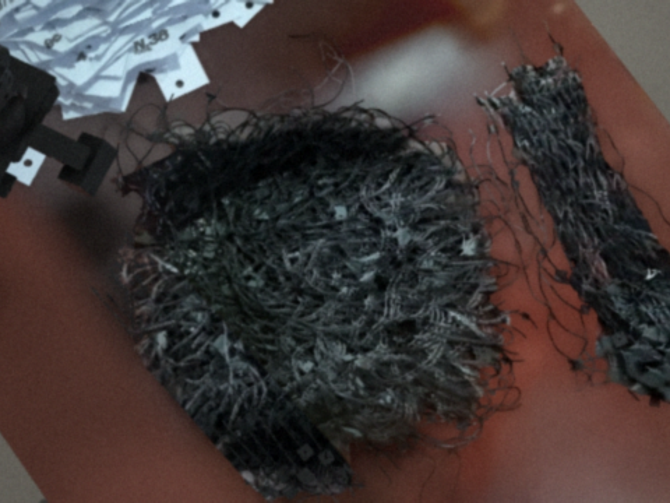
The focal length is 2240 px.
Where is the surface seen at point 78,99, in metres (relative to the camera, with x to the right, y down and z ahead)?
(-0.215, -0.127, 1.887)

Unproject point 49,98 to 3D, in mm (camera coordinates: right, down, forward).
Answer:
(-228, -122, 1794)

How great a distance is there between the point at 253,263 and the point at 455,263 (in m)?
0.166

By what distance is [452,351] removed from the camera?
1816 millimetres

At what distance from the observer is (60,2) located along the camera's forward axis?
1869 millimetres

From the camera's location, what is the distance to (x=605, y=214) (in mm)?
1851

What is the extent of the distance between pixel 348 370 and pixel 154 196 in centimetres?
22.8

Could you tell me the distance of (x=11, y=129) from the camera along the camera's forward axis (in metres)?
1.747

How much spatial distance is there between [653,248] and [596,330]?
84mm

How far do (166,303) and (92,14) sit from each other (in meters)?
0.251

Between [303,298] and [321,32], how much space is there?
239 millimetres

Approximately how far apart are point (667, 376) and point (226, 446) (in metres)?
0.363

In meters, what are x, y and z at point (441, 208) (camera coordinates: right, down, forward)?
(0.088, -0.035, 1.851)

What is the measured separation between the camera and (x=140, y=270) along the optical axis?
1.852 m

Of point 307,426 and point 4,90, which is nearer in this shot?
point 4,90

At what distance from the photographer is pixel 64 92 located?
1882mm

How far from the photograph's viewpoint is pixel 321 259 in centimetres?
182.4

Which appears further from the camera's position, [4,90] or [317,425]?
[317,425]

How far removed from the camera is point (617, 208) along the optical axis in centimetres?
185.1

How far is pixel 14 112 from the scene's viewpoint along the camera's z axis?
66.89 inches
